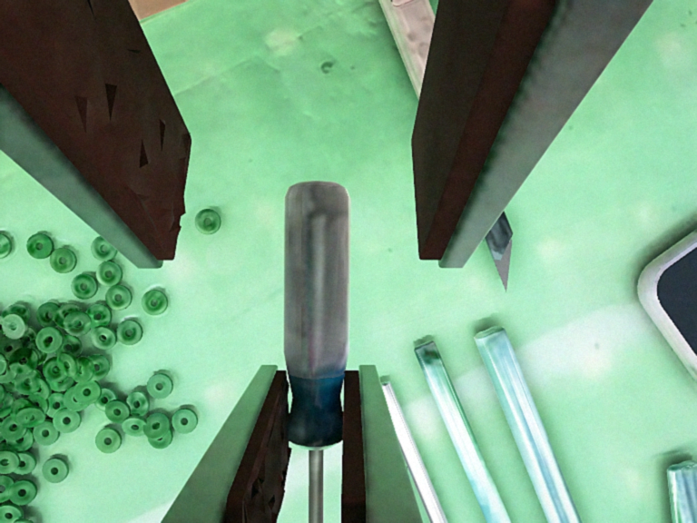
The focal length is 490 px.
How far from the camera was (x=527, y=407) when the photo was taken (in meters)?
0.185

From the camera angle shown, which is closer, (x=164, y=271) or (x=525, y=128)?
(x=525, y=128)

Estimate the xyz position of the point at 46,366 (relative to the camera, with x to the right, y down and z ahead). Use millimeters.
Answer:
(-117, 41, 190)

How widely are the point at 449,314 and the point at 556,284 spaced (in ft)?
0.146

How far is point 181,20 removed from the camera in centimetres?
19.0

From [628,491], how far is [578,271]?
9.2cm

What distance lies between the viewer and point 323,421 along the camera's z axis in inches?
3.64

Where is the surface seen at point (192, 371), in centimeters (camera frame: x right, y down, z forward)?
(-6.3, 4.4, 19.6)

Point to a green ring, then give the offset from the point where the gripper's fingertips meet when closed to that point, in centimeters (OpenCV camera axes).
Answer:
(106, 448), offset (-9.0, 4.1, 9.2)

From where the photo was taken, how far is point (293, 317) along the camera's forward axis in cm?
9.2

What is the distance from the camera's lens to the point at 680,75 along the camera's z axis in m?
0.193

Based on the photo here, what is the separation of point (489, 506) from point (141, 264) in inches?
7.02

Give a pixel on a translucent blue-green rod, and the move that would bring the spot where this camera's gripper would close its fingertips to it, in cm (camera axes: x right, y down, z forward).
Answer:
[465,444], offset (5.2, 3.9, 8.9)

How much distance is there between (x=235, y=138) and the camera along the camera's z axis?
0.194 m

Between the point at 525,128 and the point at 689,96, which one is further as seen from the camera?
the point at 689,96

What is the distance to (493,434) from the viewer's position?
197mm

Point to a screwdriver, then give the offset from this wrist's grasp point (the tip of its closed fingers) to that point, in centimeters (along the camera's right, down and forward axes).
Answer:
(315,348), offset (0.0, -1.7, -1.2)

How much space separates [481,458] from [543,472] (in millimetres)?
23

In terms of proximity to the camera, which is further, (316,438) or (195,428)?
(195,428)

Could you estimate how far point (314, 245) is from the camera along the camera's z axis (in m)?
0.089
